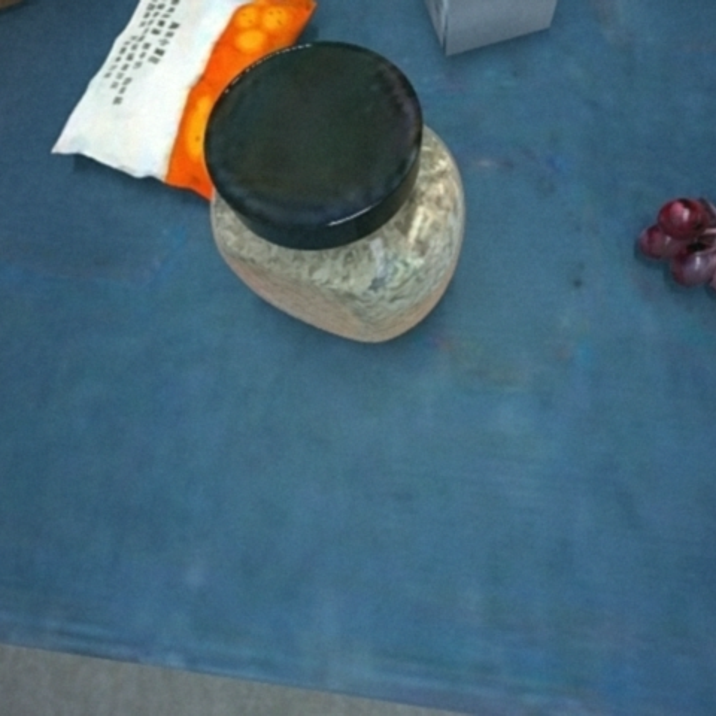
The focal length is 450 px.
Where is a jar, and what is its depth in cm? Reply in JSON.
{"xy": [399, 287], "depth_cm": 15.1}
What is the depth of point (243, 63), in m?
0.234
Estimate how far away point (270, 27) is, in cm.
23.9
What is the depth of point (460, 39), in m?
0.246
